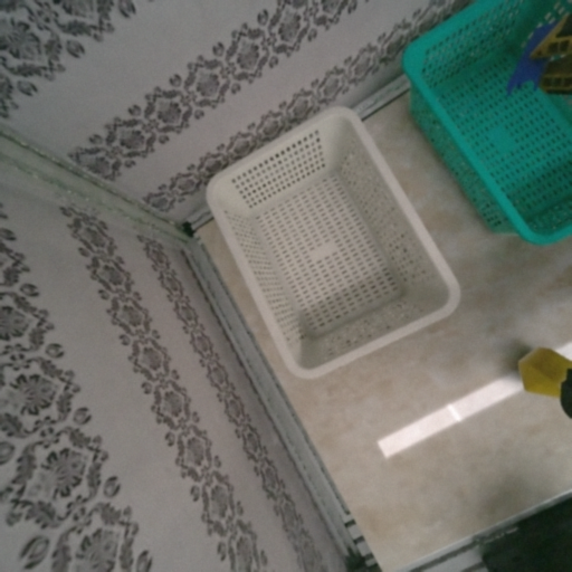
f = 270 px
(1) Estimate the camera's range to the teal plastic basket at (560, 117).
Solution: Roughly 452mm
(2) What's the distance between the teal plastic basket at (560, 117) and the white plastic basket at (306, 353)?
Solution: Roughly 583mm
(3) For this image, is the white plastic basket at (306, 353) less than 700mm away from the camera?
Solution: Yes
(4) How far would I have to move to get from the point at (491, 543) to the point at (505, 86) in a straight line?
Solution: Roughly 767mm
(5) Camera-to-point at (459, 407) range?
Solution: Roughly 447mm
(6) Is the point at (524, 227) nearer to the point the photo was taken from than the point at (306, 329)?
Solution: Yes
